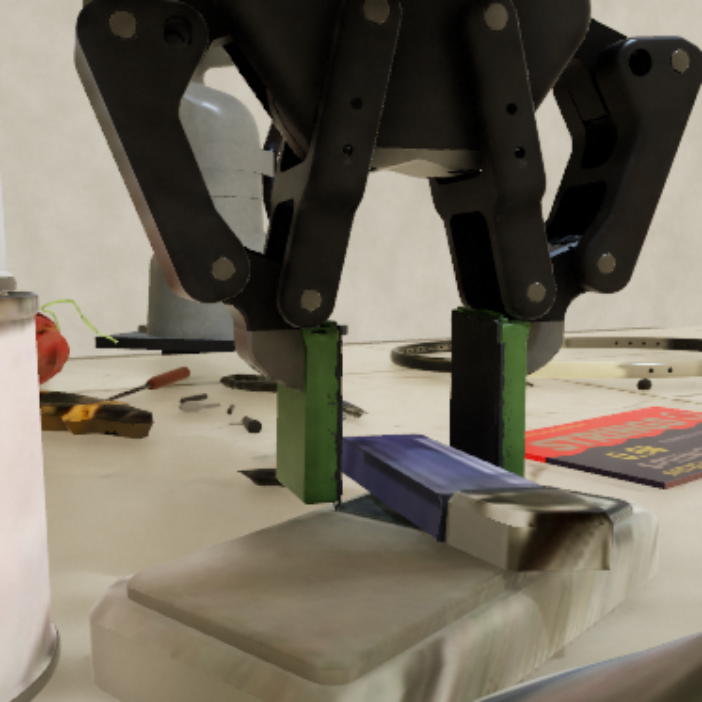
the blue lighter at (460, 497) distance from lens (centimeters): 15
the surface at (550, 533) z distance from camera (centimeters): 14
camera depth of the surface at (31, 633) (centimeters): 13
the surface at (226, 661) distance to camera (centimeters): 12
